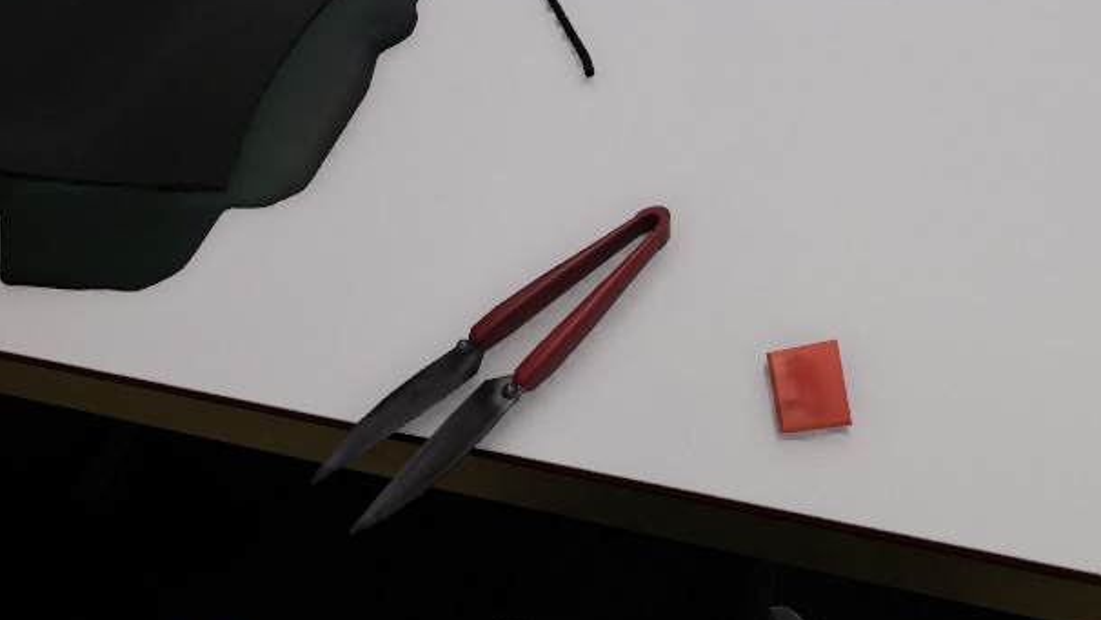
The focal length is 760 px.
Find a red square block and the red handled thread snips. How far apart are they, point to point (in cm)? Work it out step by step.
Red square block: at (803, 377), depth: about 18.2 cm
Red handled thread snips: at (567, 337), depth: about 18.9 cm
Offset in the image plane: about 5.7 cm
Depth offset = 18.9 - 18.2 = 0.7 cm
Total distance = sqrt(offset in the image plane^2 + depth offset^2) = sqrt(5.7^2 + 0.7^2) = 5.7 cm
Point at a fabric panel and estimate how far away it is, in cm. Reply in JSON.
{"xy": [15, 99], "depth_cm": 26.3}
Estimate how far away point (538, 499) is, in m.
0.204
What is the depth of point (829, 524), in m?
0.168
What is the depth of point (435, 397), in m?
0.187
